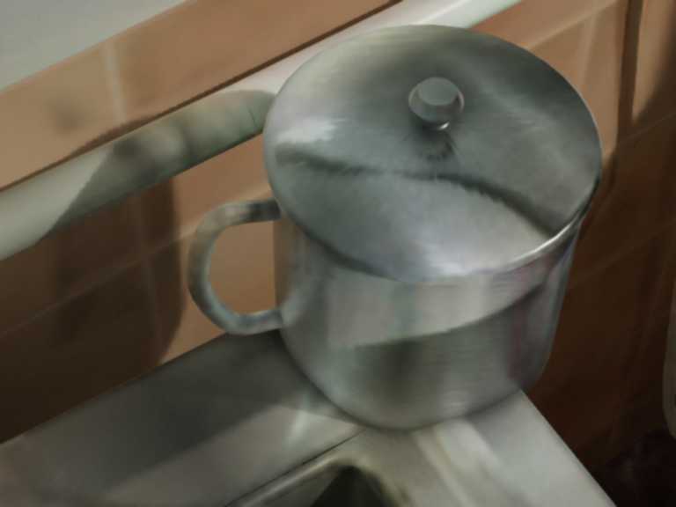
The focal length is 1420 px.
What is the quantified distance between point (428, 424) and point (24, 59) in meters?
0.218

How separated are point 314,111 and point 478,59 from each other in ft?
0.223

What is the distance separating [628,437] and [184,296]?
778 millimetres

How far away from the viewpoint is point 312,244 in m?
0.510

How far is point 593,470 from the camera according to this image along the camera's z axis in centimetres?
142.6

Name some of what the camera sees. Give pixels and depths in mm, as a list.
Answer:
- steel mug [462,176]: 505 mm

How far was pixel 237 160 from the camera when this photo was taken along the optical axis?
702 mm

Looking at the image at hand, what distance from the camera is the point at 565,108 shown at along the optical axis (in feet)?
1.748

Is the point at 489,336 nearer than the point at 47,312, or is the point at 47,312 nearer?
the point at 489,336

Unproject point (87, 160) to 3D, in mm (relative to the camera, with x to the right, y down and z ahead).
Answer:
(-104, -39, 593)

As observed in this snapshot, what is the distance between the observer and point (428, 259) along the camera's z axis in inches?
19.31

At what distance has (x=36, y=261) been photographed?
2.165 ft

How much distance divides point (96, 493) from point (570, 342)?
0.660 m

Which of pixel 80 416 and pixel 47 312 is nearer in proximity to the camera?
pixel 80 416

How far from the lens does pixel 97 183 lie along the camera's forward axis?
590 millimetres

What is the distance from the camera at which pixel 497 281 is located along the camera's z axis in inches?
19.78

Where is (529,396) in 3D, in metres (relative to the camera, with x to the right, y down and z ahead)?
(0.158, 0.118, 1.173)

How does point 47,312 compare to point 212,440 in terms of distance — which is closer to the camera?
point 212,440
